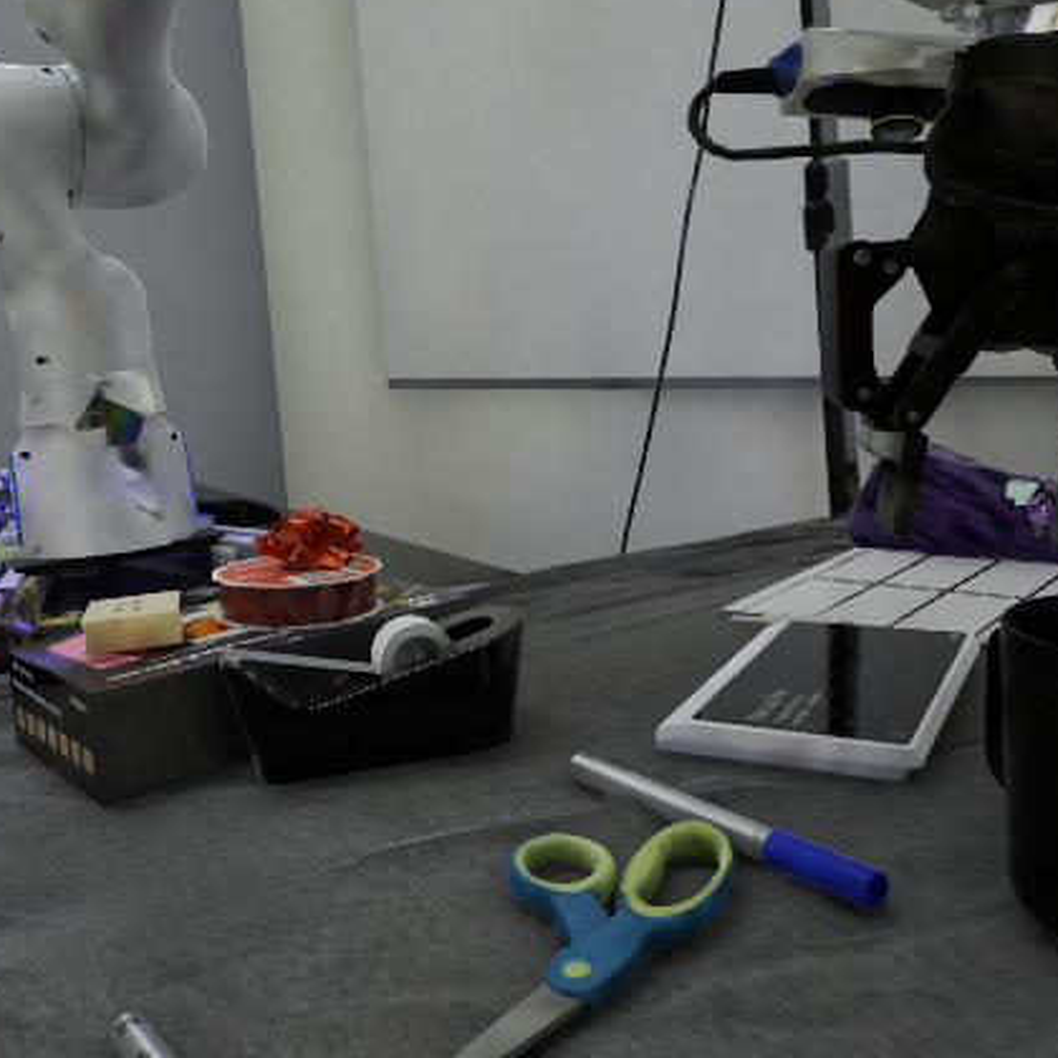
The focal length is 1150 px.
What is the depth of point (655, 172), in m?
1.38
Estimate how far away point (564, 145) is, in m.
1.53
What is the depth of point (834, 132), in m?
0.99
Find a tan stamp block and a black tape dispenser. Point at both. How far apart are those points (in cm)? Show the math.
Tan stamp block: pixel (122, 627), depth ≈ 61.0 cm
Black tape dispenser: pixel (412, 713), depth ≈ 57.8 cm
Offset in the image plane ≈ 15.9 cm
Depth offset = 61.0 - 57.8 = 3.2 cm
Distance = sqrt(offset in the image plane^2 + depth offset^2) = sqrt(15.9^2 + 3.2^2) = 16.2 cm
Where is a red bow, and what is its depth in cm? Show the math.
Location: (304, 541)
Edge pixels: (252, 539), (361, 539)
Size in pixels = 361 - 252 = 109 px
Actual size ≈ 6.4 cm
Distance = focal length * actual size / size in pixels = 1150 * 6.4 / 109 = 67.5 cm
